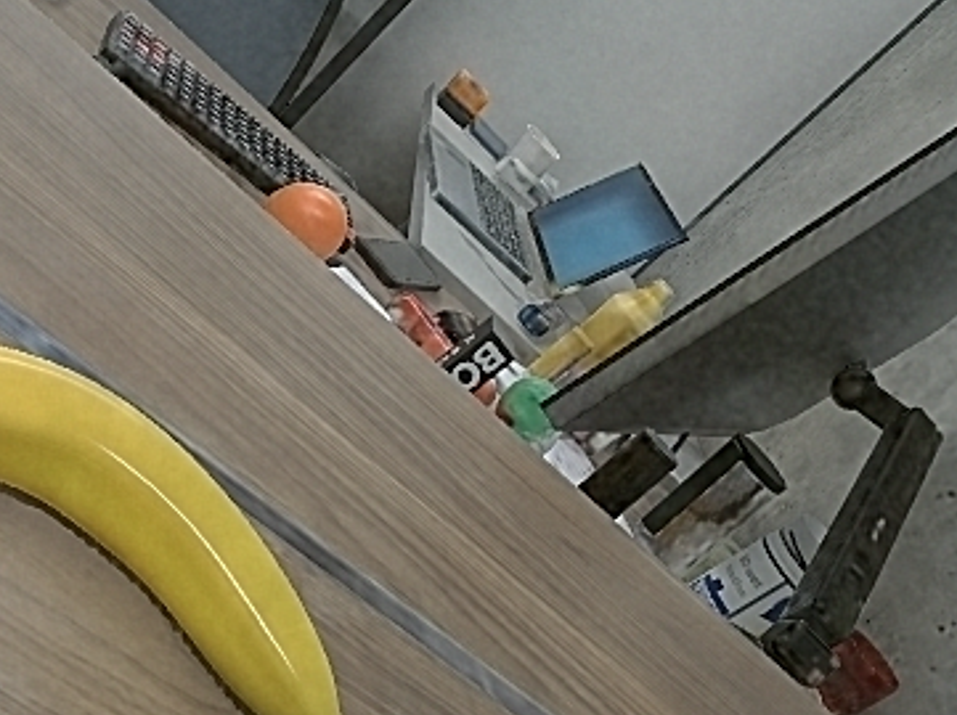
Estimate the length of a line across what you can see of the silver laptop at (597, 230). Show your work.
True size ~ 21.3 cm
Opposite edges: (540, 256), (665, 200)
Size in the image = sqrt((665 - 540)**2 + (256 - 200)**2) = 137 px
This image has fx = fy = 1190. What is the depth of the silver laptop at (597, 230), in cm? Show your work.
Depth = focal length * true size / size in the image = 1190 * 21.3 / 137 = 185.0 cm
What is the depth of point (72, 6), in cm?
115.7
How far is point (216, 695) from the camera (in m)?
0.349
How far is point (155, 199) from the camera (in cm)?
55.2
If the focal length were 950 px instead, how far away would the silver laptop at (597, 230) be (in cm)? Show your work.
Depth = focal length * true size / size in the image = 950 * 21.3 / 137 = 147.7 cm
